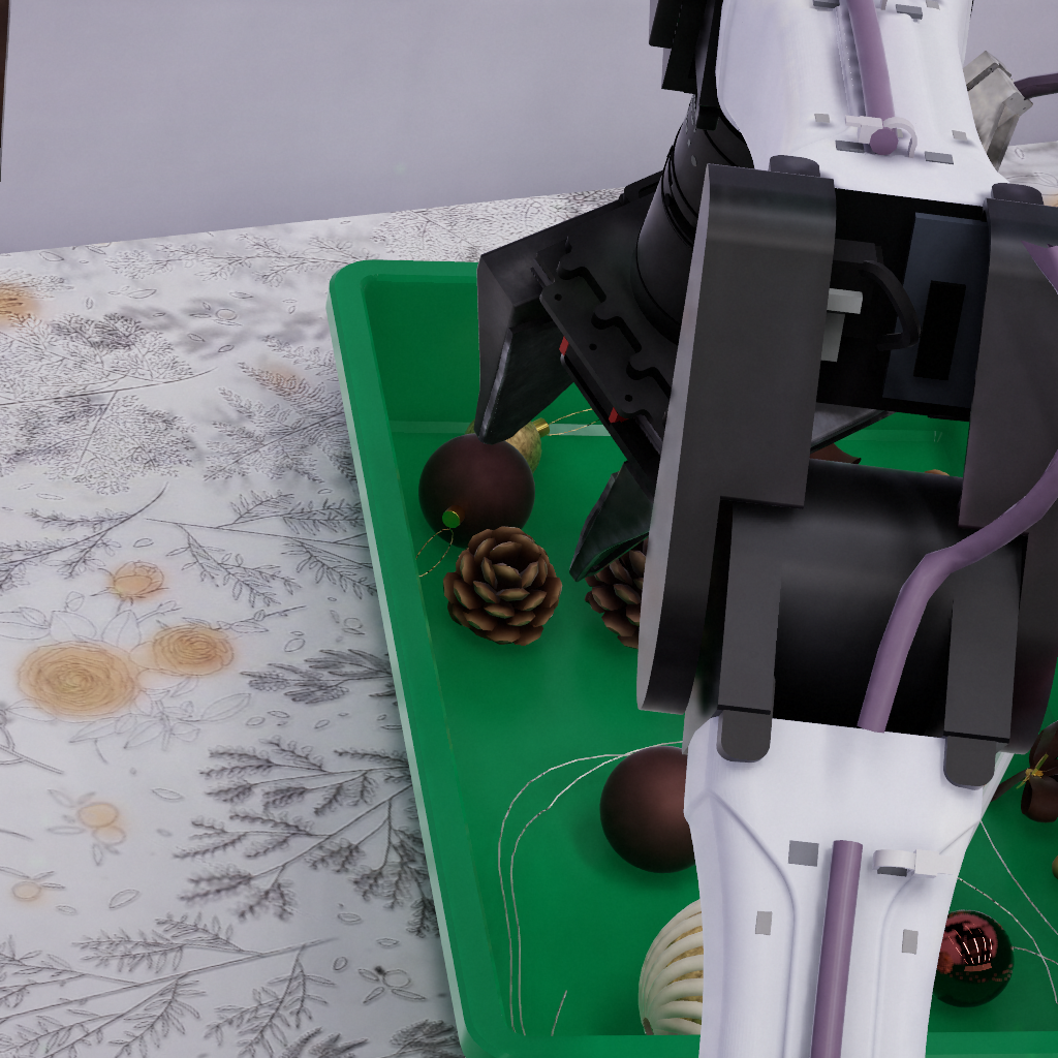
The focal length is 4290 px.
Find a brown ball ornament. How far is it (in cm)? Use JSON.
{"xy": [466, 507], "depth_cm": 144.5}
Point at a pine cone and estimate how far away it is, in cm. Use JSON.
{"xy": [488, 596], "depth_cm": 140.8}
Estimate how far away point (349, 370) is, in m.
1.44
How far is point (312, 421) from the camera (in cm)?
152.3
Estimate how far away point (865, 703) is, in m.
0.94
